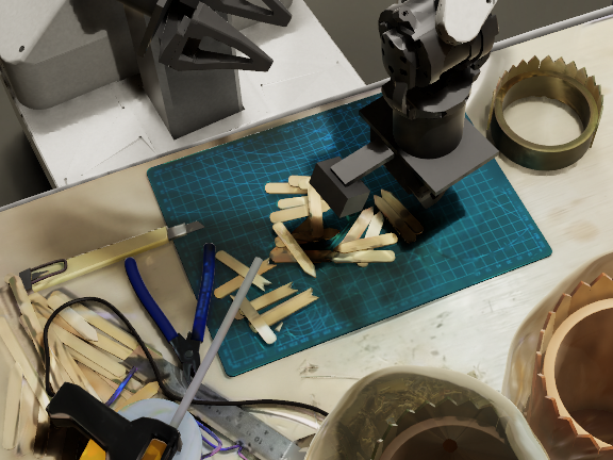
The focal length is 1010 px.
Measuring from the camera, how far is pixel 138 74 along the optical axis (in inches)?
64.13

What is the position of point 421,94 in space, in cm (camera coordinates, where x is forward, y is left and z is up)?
(76.3, -8.7, 10.3)

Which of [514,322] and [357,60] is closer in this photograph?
[514,322]

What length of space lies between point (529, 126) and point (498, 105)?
5.5cm

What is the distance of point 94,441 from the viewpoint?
2.454 feet

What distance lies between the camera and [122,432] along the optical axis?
2.445 feet

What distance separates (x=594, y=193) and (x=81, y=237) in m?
0.469

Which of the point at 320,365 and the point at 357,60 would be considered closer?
the point at 320,365

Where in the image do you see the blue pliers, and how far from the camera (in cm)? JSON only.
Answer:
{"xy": [194, 338], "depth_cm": 84.4}

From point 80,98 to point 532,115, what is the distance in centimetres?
85.5

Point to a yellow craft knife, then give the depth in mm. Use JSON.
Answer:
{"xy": [81, 264], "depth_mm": 889}

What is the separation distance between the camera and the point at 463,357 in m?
0.844

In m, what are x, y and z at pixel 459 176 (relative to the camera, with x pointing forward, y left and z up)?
(0.802, -0.121, 0.043)

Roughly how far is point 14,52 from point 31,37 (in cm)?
3.6

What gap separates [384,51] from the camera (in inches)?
28.39

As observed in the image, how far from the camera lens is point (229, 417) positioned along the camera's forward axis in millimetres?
815

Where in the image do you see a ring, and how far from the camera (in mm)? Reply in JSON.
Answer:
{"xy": [522, 84], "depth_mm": 953}

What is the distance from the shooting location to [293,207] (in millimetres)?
921

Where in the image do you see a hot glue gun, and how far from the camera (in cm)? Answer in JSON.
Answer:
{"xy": [106, 445], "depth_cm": 74.1}

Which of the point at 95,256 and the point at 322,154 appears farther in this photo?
the point at 322,154

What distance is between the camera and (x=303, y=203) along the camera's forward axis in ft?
3.026
